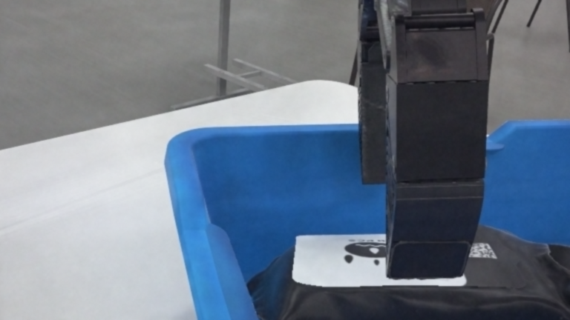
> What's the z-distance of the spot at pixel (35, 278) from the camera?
33.0 cm
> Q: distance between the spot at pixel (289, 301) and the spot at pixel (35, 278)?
16.1 cm
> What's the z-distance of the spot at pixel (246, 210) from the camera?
33.2 cm
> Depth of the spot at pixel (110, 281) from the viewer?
33.4 cm
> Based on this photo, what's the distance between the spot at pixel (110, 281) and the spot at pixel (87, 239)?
4.4 cm
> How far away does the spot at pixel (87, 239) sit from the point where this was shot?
36.7 cm
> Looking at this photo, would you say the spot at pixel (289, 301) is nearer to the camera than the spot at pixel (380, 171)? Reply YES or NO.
YES
